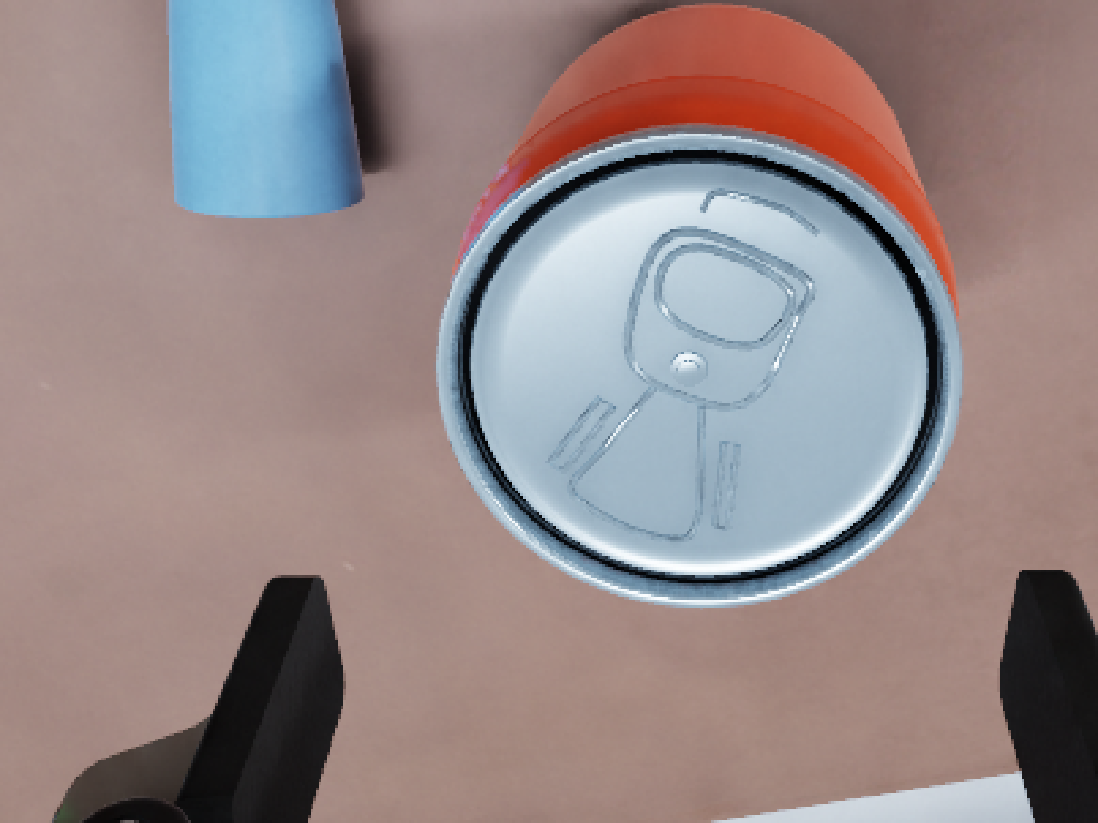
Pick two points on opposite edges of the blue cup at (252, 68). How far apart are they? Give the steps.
Real span ≈ 6.9 cm
Edge pixels: (169, 72), (345, 65)
Apparent span = sqrt((345 - 169)^2 + (72 - 65)^2) = 176 px
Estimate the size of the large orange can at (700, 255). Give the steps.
Real span ≈ 22.8 cm
Edge pixels: (700, 5), (700, 607)
Apparent span = 607 - 5 = 602 px
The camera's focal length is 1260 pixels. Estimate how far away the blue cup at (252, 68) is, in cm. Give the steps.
Distance = focal length * real span / apparent span = 1260 * 6.9 / 176 = 49.4 cm
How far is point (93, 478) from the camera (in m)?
0.68
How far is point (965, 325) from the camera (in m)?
0.61
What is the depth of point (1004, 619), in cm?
69.4
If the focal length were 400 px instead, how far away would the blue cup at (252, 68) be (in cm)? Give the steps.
Distance = focal length * real span / apparent span = 400 * 6.9 / 176 = 15.7 cm
